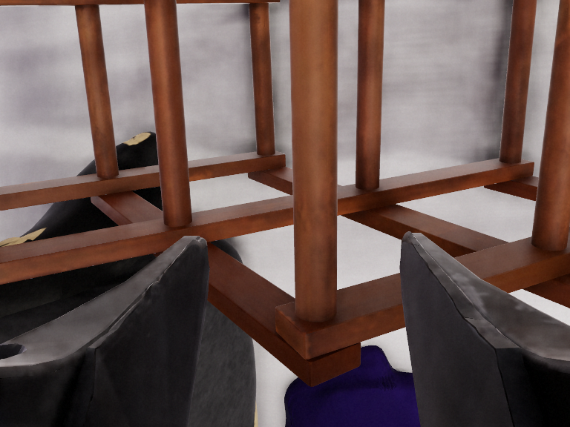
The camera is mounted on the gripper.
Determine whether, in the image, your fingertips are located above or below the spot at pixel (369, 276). In the image, the fingertips are above the spot at pixel (369, 276).
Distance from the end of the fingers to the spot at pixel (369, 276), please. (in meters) roughly 0.276 m
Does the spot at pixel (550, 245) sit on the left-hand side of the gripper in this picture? no
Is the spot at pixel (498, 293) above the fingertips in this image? No.
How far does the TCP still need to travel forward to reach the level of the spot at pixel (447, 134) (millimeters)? Around 177 mm forward.
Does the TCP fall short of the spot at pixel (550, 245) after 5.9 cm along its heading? no
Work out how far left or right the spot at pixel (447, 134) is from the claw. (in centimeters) Roughly 9.7 cm right.
